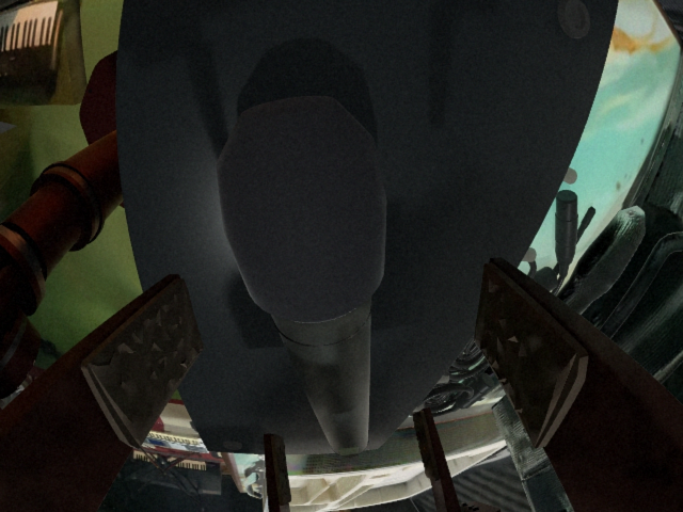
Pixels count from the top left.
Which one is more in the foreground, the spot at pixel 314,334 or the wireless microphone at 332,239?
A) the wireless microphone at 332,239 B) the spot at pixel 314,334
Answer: A
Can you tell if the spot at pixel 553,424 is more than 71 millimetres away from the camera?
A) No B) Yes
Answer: A
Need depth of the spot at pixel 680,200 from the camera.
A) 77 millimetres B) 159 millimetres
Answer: B
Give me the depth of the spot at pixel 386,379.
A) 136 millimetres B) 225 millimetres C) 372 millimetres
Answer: B
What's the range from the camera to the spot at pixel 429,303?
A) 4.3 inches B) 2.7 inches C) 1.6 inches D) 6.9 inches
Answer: D
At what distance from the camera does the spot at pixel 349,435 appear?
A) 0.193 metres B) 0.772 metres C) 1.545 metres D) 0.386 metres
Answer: A
